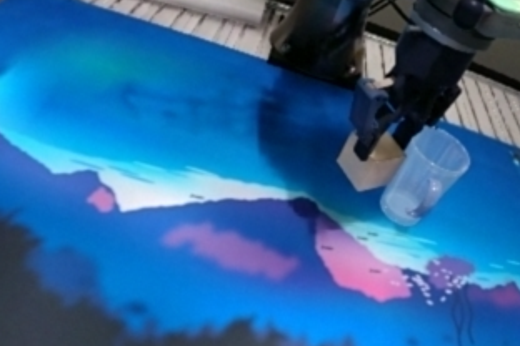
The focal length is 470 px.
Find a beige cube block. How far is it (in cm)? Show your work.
Position in the image: (387, 157)
Edges: (346, 175), (394, 140)
Size in the image = sqrt((394 - 346)^2 + (175 - 140)^2) = 59 px
True size: about 6.9 cm
Distance from the camera = focal length * true size / size in the image = 470 * 6.9 / 59 = 55.0 cm
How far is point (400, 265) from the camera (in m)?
0.615
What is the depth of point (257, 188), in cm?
63.6
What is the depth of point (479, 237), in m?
0.708
